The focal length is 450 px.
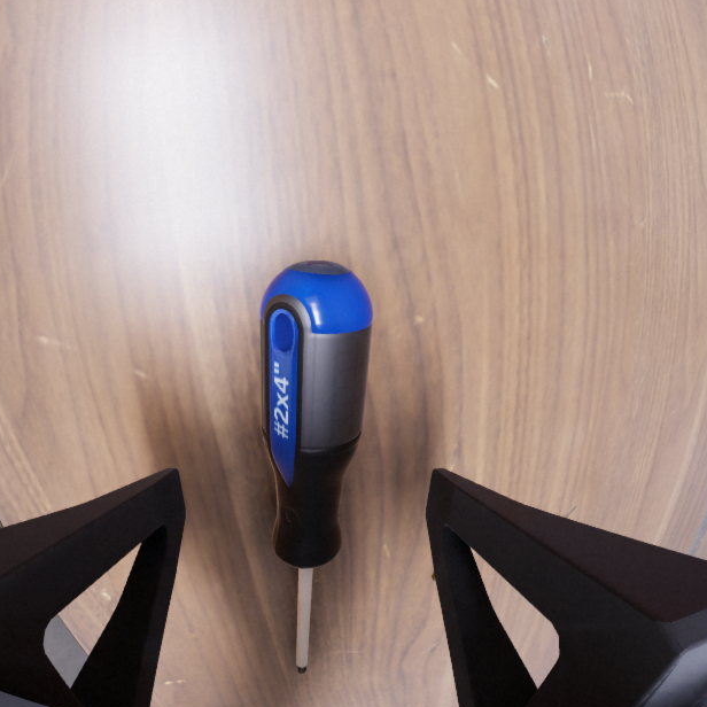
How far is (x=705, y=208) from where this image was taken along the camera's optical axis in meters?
0.185

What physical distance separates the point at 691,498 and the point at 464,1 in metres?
0.353

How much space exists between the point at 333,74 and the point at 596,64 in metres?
0.117

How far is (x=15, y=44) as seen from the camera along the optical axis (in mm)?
94

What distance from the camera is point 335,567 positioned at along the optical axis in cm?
19.2

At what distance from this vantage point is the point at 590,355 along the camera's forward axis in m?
0.190

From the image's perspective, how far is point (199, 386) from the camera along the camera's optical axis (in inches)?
5.87

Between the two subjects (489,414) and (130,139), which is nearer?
(130,139)

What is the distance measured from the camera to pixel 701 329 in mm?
211

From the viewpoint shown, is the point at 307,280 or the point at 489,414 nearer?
the point at 307,280

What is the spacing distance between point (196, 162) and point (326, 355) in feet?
0.240

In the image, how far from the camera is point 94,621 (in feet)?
0.561

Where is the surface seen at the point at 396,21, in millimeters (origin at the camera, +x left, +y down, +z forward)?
(-17, -114, 125)

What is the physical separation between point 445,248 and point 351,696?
279 millimetres

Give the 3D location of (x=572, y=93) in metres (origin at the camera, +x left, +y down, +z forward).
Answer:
(-0.091, -0.106, 0.148)

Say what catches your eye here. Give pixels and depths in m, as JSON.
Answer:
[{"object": "screwdriver", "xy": [315, 368], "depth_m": 0.122}]

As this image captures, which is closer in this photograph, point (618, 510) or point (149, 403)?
point (149, 403)

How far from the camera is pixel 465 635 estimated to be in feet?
0.243
